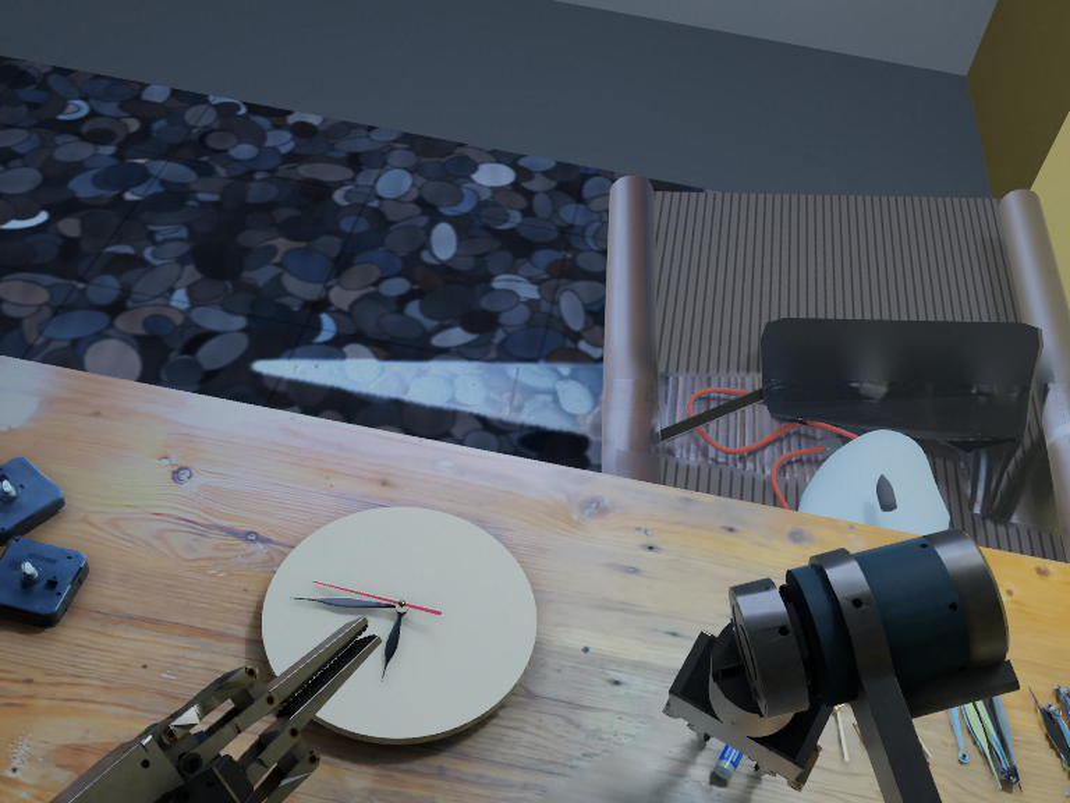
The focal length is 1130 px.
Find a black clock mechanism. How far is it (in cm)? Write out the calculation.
Location: (27, 591)
Endpoints: (30, 625), (49, 545)
Apparent size = √((49 − 30)² + (625 − 545)²) = 82 px
Physical size ≈ 6.4 cm
Distance = focal length × physical size ÷ apparent size = 1130 × 6.4 ÷ 82 = 88.2 cm
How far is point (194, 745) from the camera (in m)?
0.583
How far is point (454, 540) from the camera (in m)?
0.904
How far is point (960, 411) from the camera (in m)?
1.691
